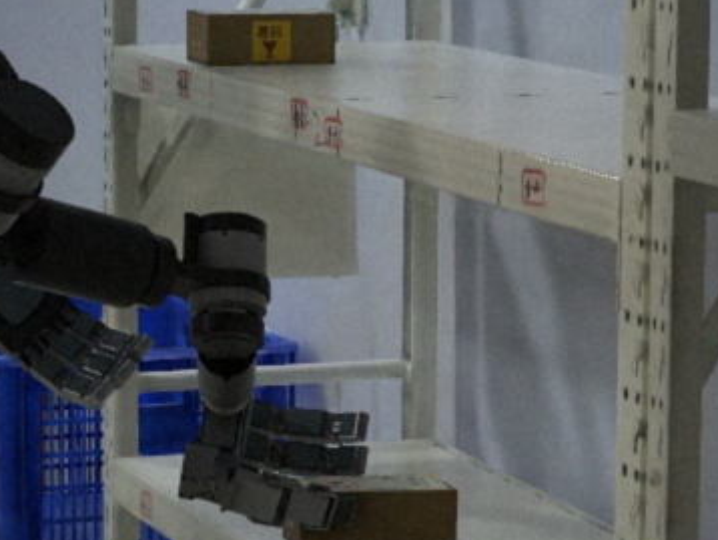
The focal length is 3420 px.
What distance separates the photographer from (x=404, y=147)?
10.025ft

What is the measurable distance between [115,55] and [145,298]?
45.64 inches

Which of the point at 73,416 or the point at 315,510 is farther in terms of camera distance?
the point at 73,416

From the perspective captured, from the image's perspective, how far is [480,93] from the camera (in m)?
3.370

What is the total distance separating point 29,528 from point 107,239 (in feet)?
5.985

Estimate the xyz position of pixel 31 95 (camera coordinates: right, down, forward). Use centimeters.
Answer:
(-25.4, -13.5, 266.0)

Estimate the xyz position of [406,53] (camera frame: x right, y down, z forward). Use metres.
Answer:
(0.053, -0.245, 3.867)

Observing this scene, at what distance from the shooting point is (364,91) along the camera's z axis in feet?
11.088

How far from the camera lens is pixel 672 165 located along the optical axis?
2.528 metres

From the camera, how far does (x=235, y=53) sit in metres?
3.648

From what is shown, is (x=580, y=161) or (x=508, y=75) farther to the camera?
(x=508, y=75)

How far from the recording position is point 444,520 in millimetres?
3079

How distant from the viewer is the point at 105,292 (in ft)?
9.072

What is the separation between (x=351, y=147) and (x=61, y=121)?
1.882ft

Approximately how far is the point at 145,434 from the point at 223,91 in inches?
43.43

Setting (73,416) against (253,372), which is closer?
(253,372)

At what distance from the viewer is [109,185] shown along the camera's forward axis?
13.035ft
